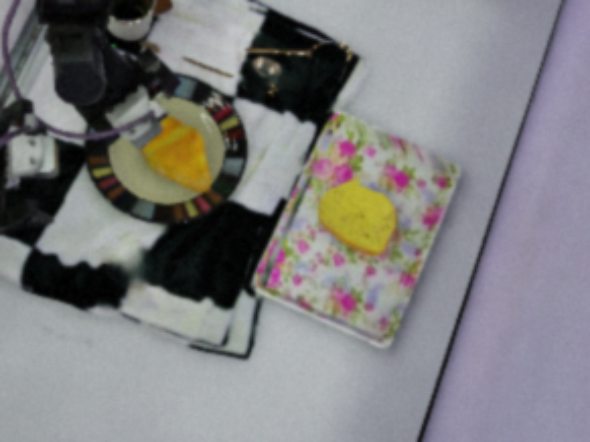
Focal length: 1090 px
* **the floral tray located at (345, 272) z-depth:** 1.6 meters
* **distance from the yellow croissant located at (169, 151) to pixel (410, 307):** 0.4 meters
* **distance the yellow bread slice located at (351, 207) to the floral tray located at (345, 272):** 0.1 meters
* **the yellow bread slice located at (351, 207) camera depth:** 1.6 meters
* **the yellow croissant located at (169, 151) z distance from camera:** 1.5 meters
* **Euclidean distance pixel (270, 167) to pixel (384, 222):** 0.2 meters
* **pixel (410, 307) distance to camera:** 1.6 meters
